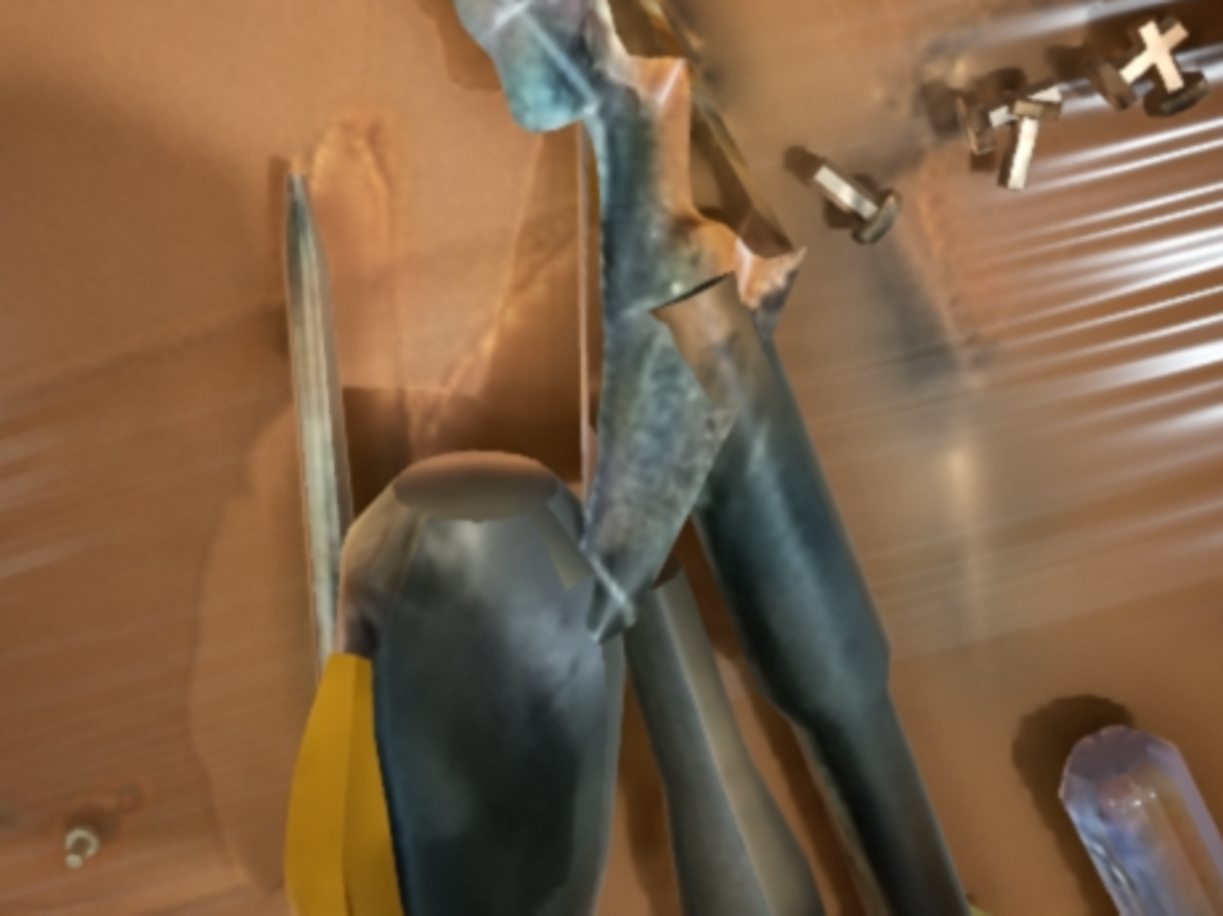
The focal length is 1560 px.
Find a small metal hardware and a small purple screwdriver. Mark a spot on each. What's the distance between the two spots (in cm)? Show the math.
Small metal hardware: at (1147, 57), depth ≈ 13.2 cm
Small purple screwdriver: at (1134, 789), depth ≈ 14.7 cm
Gap across the image ≈ 6.6 cm
Depth gap = 14.7 - 13.2 = 1.5 cm
Straight-line distance = sqrt(gap across the image^2 + depth gap^2) = sqrt(6.6^2 + 1.5^2) = 6.8 cm
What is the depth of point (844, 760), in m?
0.145
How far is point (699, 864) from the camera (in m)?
0.147
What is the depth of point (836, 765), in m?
0.145
